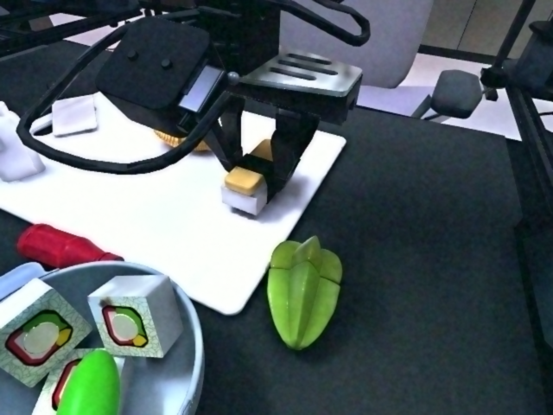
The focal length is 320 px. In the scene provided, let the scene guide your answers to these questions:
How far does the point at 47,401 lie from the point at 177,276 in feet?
0.336

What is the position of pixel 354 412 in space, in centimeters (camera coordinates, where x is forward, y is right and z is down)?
(19.0, 4.6, 12.0)

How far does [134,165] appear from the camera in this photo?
0.142m

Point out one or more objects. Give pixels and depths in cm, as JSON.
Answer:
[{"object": "green star fruit", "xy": [307, 303], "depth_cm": 20.1}, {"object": "toy cleaver", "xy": [82, 119], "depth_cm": 40.2}, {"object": "omelette sushi", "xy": [244, 182], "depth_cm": 26.8}]

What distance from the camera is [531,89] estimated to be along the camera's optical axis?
0.511 meters

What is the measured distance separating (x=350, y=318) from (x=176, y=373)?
121mm

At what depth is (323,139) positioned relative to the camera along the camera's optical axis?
0.403m

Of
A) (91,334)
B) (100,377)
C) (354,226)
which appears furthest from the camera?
(354,226)

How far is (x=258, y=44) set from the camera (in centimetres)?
20.2

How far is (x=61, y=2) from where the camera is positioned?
0.776m

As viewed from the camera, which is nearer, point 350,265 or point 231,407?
point 231,407

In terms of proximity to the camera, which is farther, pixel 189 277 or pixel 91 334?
pixel 189 277

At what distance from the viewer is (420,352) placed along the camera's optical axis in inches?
8.57

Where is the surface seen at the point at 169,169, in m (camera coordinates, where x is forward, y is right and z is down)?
(0.343, -0.113, -0.040)

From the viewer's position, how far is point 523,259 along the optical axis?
0.760 feet

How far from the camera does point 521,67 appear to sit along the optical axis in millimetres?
547

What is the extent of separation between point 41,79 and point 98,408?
1.794 feet

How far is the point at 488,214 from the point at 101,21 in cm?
85.3
